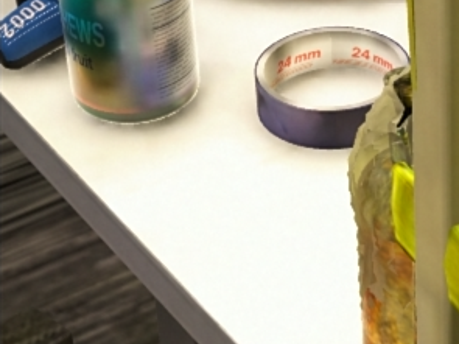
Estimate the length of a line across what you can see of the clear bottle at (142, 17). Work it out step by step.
Physical size ≈ 7.1 cm
Opposite edges: (62, 27), (192, 12)
Apparent size = √((192 − 62)² + (27 − 12)²) = 131 px
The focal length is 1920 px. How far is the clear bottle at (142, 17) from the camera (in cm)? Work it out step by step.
Depth = focal length × physical size / apparent size = 1920 × 7.1 / 131 = 104.1 cm
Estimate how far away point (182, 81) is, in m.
1.06
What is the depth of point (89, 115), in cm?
107.0
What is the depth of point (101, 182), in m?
1.02
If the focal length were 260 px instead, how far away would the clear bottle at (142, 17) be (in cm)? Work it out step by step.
Depth = focal length × physical size / apparent size = 260 × 7.1 / 131 = 14.1 cm
